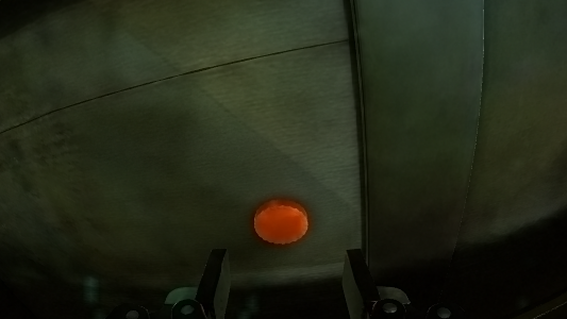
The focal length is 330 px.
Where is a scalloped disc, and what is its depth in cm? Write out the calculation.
Pixel: (289, 221)
Endpoints: (254, 221), (307, 221)
Span in the image = 307 - 254 = 53 px
True span ≈ 3.1 cm
Distance from the camera = focal length · true span / span in the image = 330 · 3.1 / 53 = 19.3 cm
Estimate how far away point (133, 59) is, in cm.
14.7
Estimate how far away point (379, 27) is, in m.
0.14
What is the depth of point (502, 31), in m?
0.14
